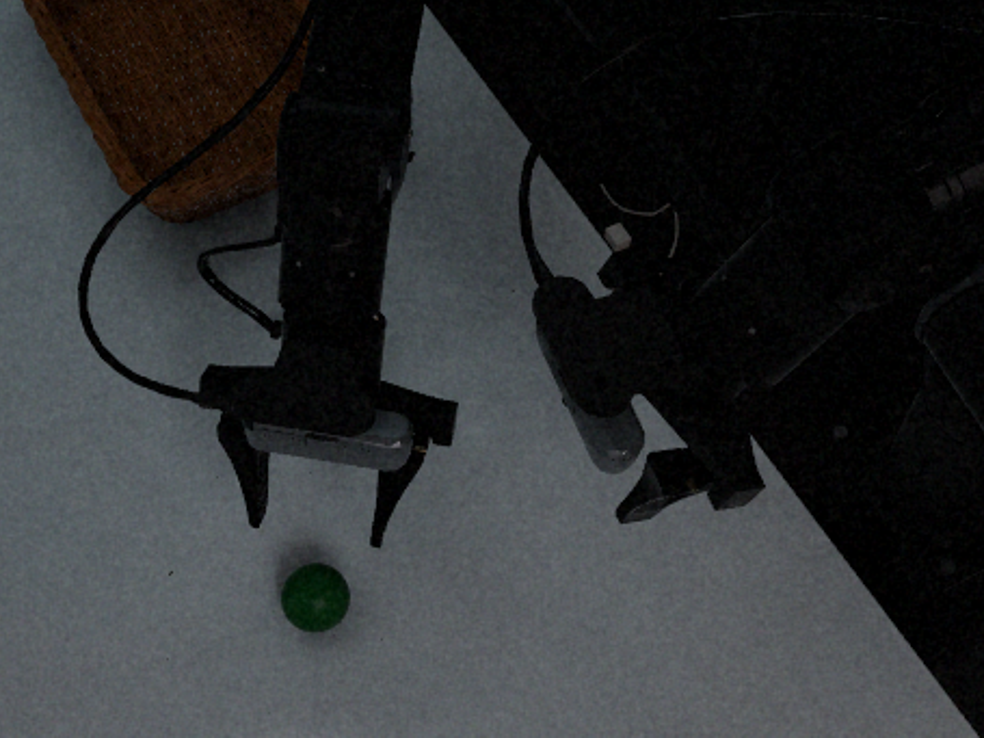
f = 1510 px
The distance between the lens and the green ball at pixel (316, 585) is 36 in.
